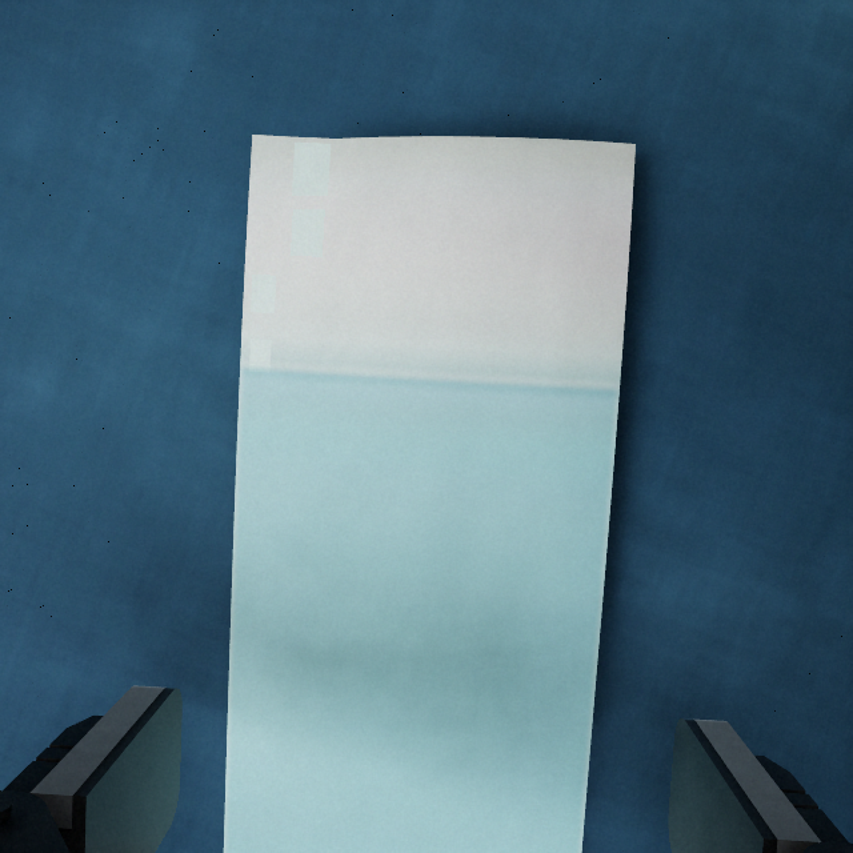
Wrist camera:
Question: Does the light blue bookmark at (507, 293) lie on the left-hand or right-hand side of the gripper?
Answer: right

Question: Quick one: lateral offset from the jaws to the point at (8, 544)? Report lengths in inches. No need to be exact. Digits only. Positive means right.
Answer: -3

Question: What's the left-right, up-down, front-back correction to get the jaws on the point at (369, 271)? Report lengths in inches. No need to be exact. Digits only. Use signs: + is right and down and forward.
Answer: +0, -3, +1

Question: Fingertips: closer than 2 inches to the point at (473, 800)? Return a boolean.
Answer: True

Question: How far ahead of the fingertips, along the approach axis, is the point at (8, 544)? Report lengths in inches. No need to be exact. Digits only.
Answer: 1

